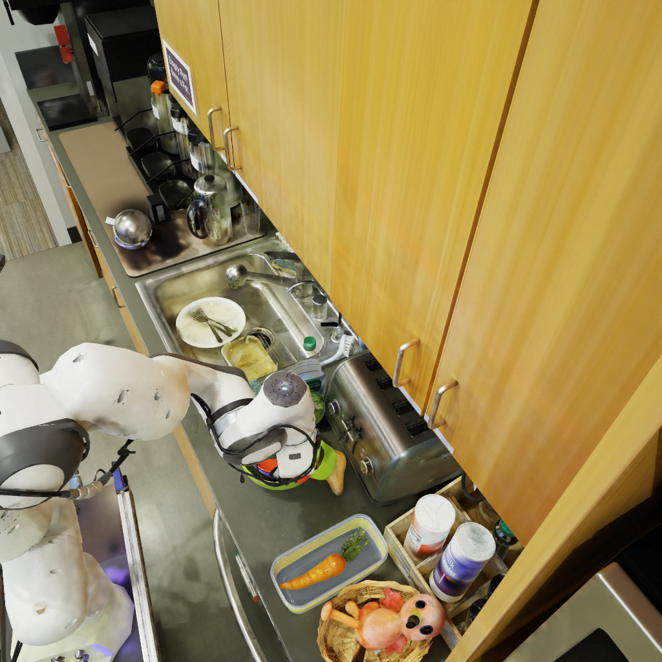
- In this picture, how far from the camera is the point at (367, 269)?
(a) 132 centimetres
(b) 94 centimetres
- b
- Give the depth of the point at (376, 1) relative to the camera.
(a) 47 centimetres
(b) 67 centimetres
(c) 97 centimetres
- b
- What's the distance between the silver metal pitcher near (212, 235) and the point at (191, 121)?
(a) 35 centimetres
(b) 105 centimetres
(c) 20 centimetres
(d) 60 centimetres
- a
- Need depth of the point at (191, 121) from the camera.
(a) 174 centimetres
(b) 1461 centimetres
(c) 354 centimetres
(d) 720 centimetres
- a
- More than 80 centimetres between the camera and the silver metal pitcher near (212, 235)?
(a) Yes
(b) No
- a
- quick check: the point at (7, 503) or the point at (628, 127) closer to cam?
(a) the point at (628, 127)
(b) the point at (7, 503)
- a
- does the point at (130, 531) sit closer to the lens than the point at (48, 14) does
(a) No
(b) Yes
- b
